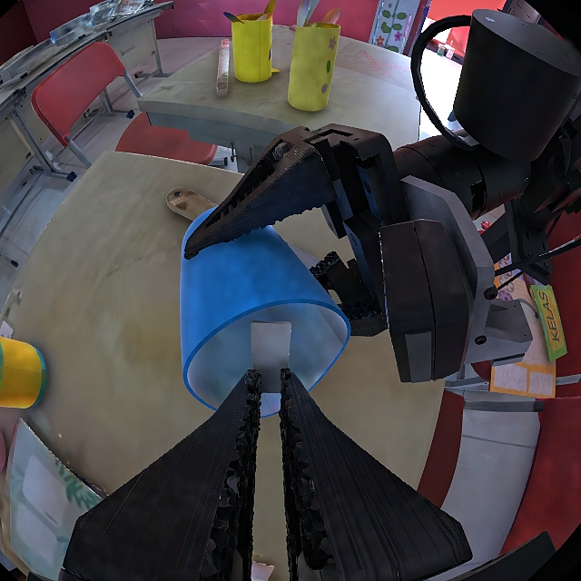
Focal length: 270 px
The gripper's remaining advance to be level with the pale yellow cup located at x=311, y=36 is 281 millimeters.
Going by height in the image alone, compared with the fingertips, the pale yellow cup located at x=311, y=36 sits higher.
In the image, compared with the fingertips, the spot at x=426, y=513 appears lower.
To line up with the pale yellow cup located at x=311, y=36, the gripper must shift right.
